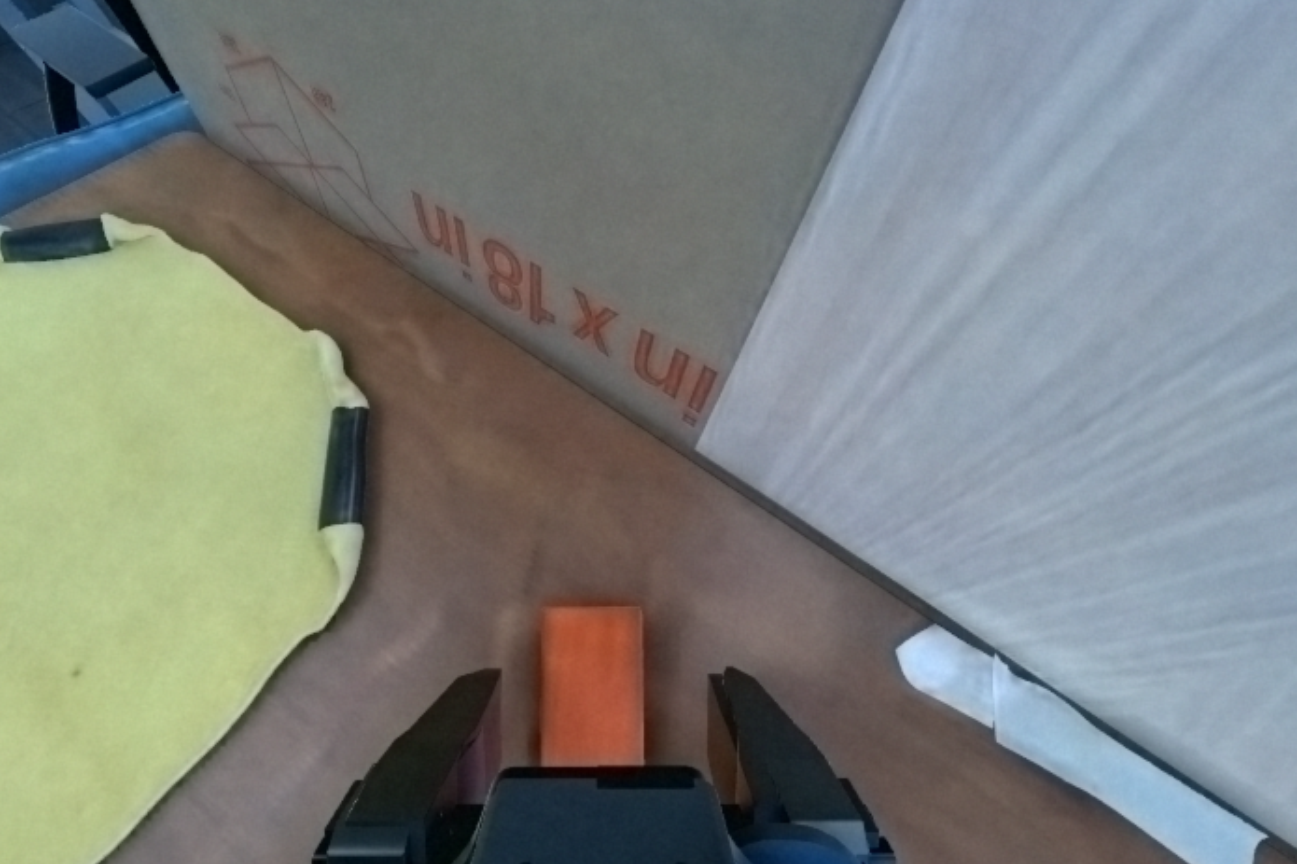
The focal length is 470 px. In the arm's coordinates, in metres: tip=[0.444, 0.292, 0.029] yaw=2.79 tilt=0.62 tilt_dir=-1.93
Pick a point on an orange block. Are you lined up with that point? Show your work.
Orange block: at (594, 689)
Where the gripper would land if lowered vertically: (603, 696)
Offset right in the picture ~ -0.002 m
Offset up in the picture ~ 0.002 m
Picture right, in the arm's axes = (cos(yaw), sin(yaw)) = (cos(2.79), sin(2.79)) = (-0.939, 0.344)
Picture up, in the arm's axes = (-sin(yaw), cos(yaw)) = (-0.344, -0.939)
Move = offset right * picture right + offset up * picture up = -0.002 * (-0.939, 0.344) + 0.002 * (-0.344, -0.939) = (0.001, -0.003) m
Target = tip + move = (0.444, 0.292) + (0.001, -0.003) = (0.445, 0.289) m
Length of the move = sqrt(0.001**2 + (-0.003)**2) = 0.003 m
Lined up (within 0.02 m)? 0.003 < 0.02, so yes
